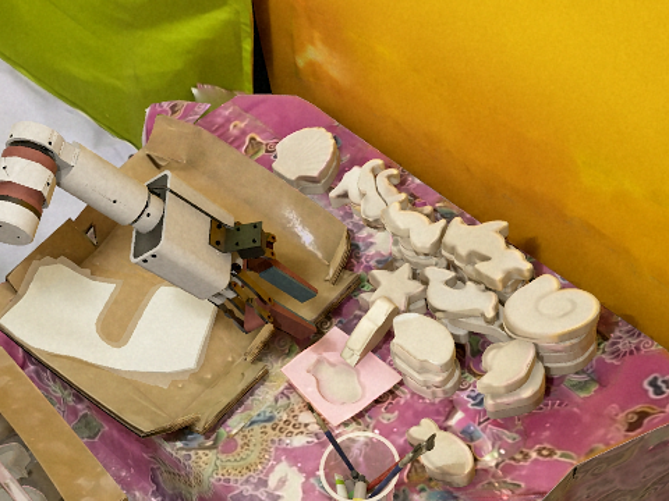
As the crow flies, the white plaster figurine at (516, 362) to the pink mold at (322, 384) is 0.20 m.
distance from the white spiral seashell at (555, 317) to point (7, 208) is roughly 0.54 m
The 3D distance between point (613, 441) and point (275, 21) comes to 0.67 m.
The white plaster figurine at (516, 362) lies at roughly 1.42 m from the camera.
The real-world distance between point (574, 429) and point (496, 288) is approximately 0.15 m.
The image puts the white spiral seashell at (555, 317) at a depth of 1.42 m.
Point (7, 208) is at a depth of 1.17 m.
